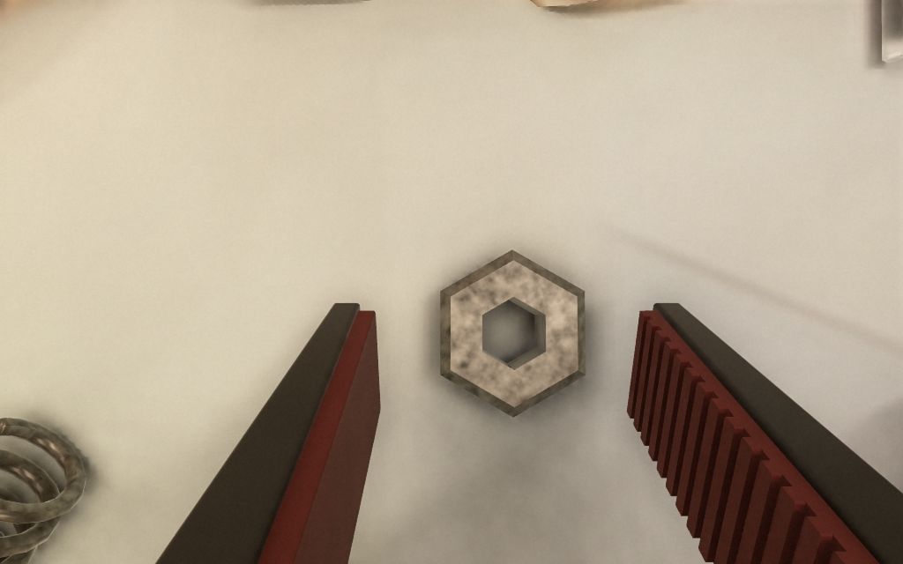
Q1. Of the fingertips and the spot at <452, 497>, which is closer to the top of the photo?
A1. the fingertips

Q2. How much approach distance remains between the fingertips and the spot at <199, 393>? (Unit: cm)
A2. approx. 2.0 centimetres

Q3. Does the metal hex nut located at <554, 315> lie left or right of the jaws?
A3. right

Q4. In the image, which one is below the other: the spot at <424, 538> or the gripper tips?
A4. the spot at <424, 538>

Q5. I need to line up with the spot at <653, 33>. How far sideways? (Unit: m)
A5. right by 0.039 metres

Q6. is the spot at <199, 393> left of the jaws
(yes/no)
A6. yes

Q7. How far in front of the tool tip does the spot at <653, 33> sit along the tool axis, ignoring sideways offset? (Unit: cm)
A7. approx. 5.4 centimetres

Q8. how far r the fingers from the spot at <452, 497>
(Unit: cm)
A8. approx. 4.3 centimetres

